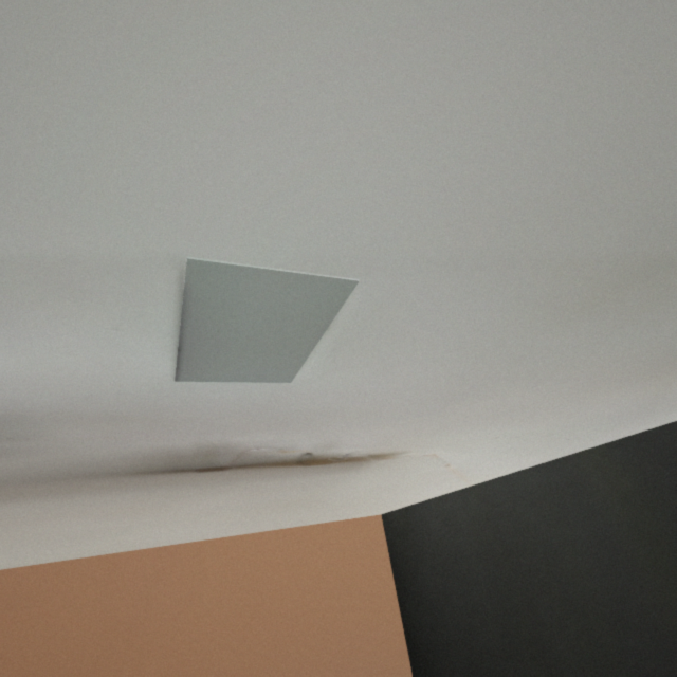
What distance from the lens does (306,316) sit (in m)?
0.22

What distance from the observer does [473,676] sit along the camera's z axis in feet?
2.95

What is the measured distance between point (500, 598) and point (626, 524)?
1.188 feet

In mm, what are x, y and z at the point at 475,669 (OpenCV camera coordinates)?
(319, 769, 895)

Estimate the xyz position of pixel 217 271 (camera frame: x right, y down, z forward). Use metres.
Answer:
(-0.054, -0.030, 0.172)

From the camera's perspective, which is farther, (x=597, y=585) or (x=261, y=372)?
(x=597, y=585)

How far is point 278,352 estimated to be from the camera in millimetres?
248

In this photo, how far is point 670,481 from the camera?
0.57m

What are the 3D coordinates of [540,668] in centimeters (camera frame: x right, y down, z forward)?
(39.2, 64.0, 74.7)

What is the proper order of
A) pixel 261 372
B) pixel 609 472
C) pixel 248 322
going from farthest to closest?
1. pixel 609 472
2. pixel 261 372
3. pixel 248 322

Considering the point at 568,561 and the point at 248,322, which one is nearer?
the point at 248,322

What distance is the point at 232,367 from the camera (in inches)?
10.05

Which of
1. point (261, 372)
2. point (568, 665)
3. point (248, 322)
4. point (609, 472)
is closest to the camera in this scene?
point (248, 322)

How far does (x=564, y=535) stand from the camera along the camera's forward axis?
71.8 centimetres

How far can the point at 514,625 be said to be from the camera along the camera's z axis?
805 mm

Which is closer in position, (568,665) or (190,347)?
(190,347)

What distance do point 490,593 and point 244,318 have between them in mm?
967

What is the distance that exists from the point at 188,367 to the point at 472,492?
0.88 meters

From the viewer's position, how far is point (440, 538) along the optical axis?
3.382 ft

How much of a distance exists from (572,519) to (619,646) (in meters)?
0.19

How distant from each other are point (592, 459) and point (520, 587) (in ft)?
1.09

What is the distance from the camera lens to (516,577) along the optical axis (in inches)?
31.78

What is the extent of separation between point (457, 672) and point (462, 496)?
42.6 cm
